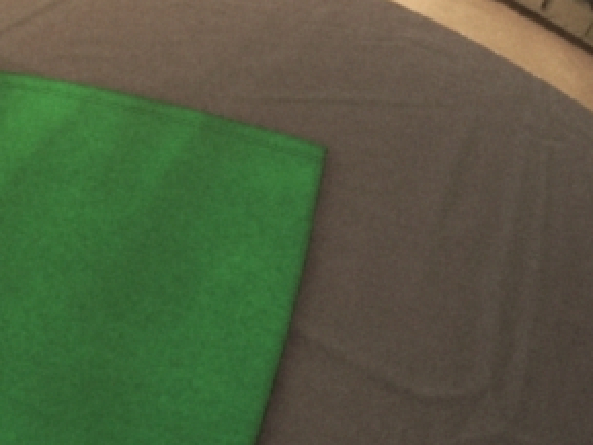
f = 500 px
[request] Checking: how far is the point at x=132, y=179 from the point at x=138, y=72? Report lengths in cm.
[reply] 12 cm
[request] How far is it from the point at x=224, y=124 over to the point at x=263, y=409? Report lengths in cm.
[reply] 20 cm
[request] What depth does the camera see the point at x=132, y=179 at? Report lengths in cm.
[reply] 29 cm
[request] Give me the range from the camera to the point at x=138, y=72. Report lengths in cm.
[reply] 37 cm
